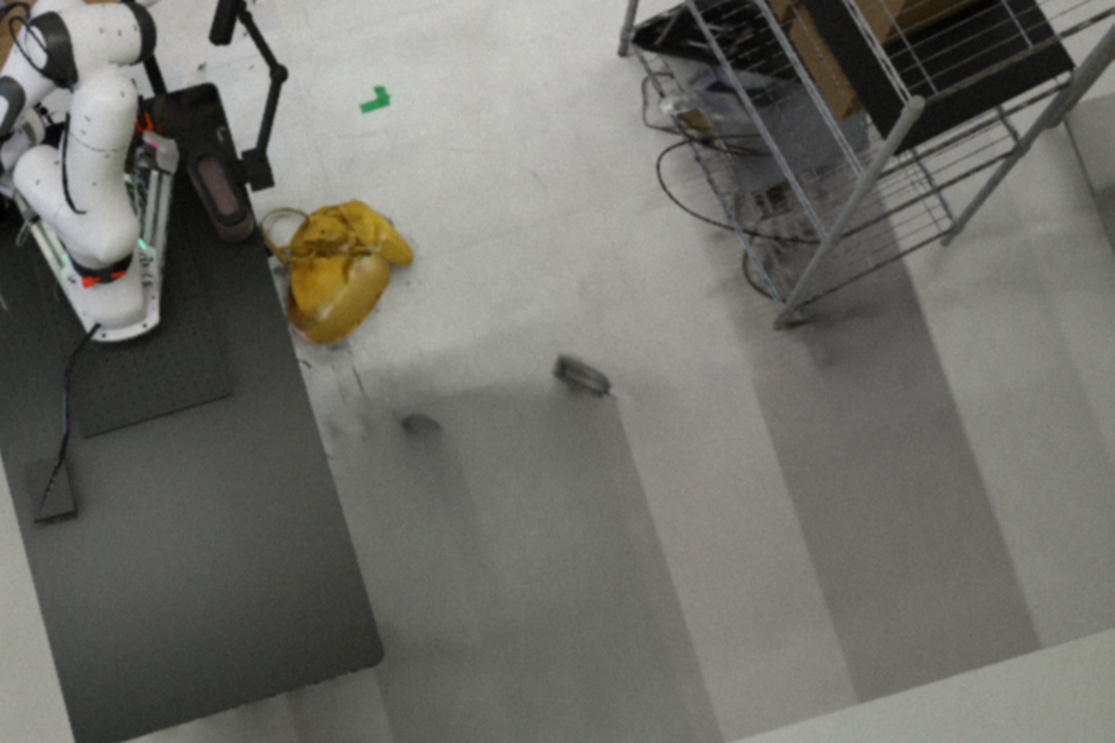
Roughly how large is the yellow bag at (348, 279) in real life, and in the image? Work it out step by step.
Actual size ≈ 28.5 cm
Opposite edges: (324, 205), (362, 322)
Size in the image = √((362 − 324)² + (322 − 205)²) = 123 px
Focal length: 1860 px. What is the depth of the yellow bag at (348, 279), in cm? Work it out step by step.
Distance = focal length × actual size ÷ size in the image = 1860 × 28.5 ÷ 123 = 431.0 cm
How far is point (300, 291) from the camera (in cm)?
431.8
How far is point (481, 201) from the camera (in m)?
4.453
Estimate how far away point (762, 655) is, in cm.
424.3
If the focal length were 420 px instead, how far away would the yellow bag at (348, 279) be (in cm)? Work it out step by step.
Distance = focal length × actual size ÷ size in the image = 420 × 28.5 ÷ 123 = 97.3 cm
